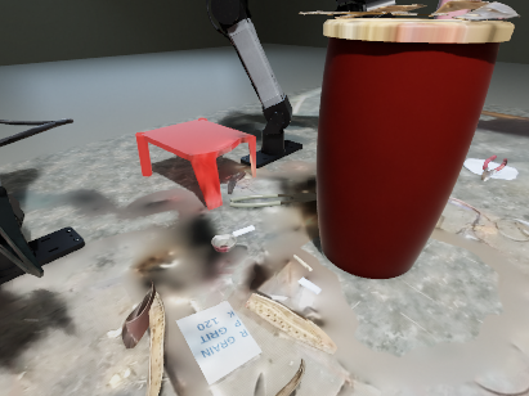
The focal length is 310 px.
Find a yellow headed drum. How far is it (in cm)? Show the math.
Location: (373, 184)
Endpoints: (330, 260), (421, 19)
Apparent size = sqrt((421 - 330)**2 + (260 - 19)**2) = 258 px
True size ~ 32.8 cm
Distance from the camera = focal length * true size / apparent size = 310 * 32.8 / 258 = 39.4 cm
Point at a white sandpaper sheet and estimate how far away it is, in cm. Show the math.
Location: (214, 356)
Endpoints: (193, 352), (241, 322)
Apparent size = sqrt((241 - 193)**2 + (352 - 322)**2) = 57 px
True size ~ 6.9 cm
Distance from the camera = focal length * true size / apparent size = 310 * 6.9 / 57 = 37.5 cm
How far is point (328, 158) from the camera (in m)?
0.406
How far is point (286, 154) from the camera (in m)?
0.879
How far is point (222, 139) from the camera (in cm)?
68.1
